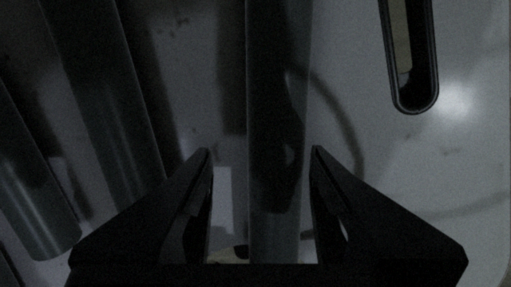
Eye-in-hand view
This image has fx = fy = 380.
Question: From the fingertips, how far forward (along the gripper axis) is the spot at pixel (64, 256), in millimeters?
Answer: approximately 12 millimeters

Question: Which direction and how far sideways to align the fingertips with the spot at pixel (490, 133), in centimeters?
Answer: right: 11.1 centimeters

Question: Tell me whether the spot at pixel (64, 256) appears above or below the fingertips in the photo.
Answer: below

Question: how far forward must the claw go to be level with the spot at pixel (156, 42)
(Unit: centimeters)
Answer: approximately 3.6 centimeters

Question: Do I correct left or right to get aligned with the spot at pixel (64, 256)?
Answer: left

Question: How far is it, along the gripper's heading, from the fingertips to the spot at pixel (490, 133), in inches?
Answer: approximately 1.0 inches

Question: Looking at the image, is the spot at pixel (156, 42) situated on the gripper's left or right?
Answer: left

